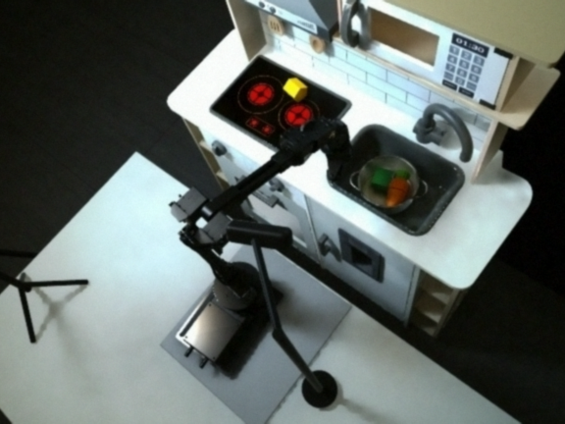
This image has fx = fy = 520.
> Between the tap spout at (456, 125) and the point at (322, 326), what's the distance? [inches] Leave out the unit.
18.6
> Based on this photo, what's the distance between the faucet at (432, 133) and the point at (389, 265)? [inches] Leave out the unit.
11.3
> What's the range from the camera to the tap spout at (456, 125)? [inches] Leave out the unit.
36.6
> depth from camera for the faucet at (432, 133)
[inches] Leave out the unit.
41.0
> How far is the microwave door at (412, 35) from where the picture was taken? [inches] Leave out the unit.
30.8
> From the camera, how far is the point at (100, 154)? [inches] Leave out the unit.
75.1
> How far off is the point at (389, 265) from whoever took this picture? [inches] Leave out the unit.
43.9
